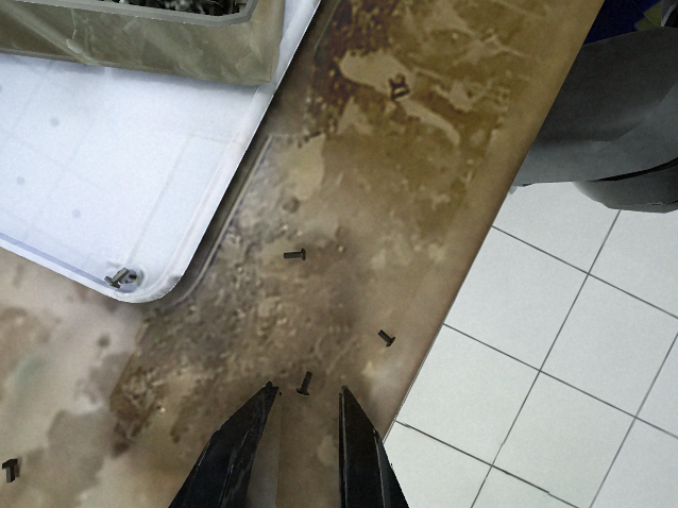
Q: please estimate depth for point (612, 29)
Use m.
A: approx. 0.526m
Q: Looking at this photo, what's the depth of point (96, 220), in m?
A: approx. 0.088m
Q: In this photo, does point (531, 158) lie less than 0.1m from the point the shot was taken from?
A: no
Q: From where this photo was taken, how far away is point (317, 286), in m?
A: approx. 0.097m
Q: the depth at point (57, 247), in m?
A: approx. 0.088m
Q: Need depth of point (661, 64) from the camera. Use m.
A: approx. 0.175m
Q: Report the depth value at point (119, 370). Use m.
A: approx. 0.097m
